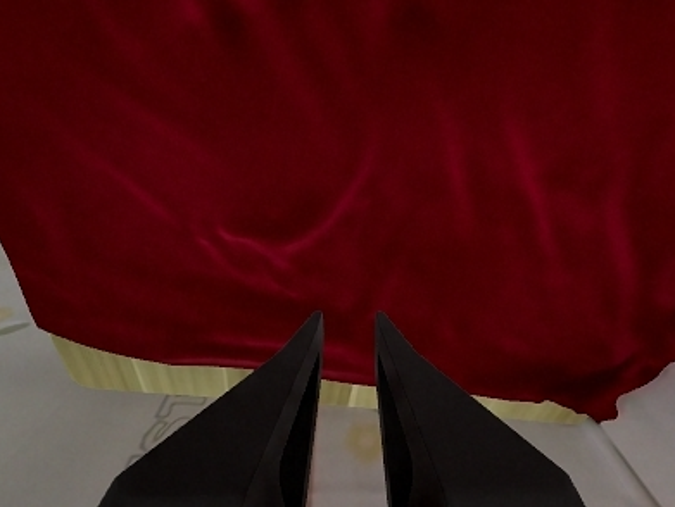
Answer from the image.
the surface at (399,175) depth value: 22.3 centimetres
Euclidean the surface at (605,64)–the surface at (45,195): 39.5 centimetres
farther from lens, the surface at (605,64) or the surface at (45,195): The surface at (45,195)
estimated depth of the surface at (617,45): 17.5 centimetres
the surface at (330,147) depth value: 21.6 centimetres
